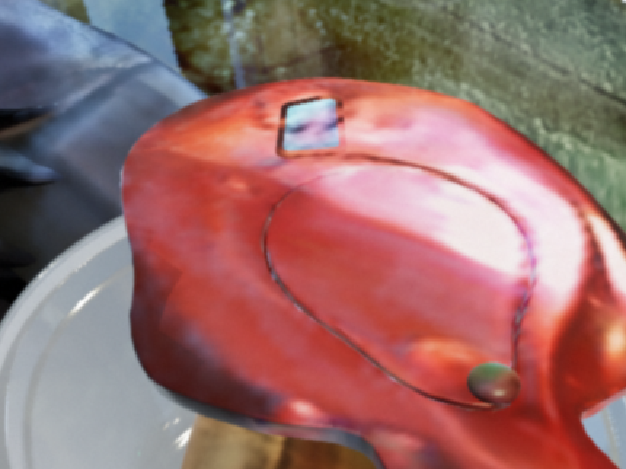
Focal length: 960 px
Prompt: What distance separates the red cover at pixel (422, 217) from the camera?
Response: The red cover at pixel (422, 217) sits about 295 mm away.

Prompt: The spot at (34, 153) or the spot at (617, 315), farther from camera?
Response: Probably the spot at (34, 153).

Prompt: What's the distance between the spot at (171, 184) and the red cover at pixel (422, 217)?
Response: Around 84 mm, point to point.

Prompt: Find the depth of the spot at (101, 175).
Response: That's 427 mm.

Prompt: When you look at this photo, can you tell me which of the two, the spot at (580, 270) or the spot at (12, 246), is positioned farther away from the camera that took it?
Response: The spot at (12, 246) sits farther back.

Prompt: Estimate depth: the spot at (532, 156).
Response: Its depth is about 333 mm.

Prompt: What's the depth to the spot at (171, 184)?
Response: 315 mm from the camera.

